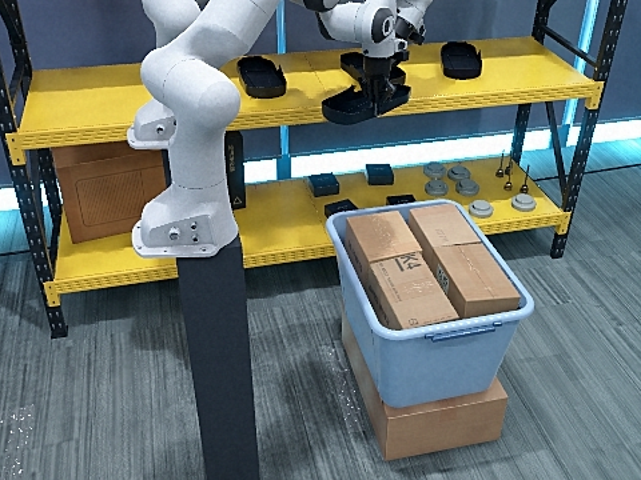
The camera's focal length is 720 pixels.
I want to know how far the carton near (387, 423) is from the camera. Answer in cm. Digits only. 199
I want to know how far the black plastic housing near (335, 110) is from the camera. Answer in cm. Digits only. 208
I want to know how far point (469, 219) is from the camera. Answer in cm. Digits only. 219
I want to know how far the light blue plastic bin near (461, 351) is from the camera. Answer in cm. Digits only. 189
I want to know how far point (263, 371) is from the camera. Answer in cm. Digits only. 239
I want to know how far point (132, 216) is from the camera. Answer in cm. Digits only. 263
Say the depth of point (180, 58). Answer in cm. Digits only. 137
